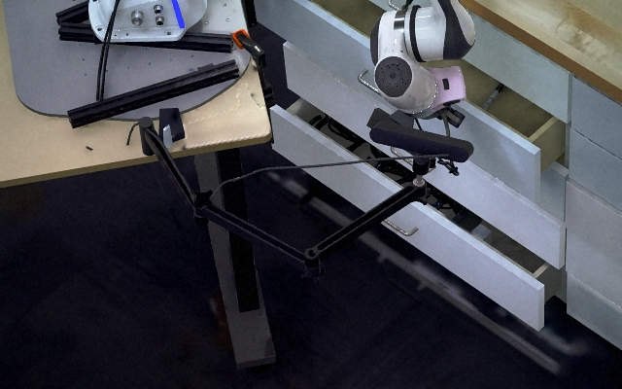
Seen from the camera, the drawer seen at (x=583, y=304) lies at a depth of 15.6 feet.
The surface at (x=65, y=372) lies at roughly 16.3 feet from the camera.
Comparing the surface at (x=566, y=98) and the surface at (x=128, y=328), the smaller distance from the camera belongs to the surface at (x=566, y=98).
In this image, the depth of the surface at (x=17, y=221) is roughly 17.2 feet.
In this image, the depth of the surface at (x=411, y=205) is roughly 16.0 feet.
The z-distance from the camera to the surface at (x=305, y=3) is 15.3 feet.
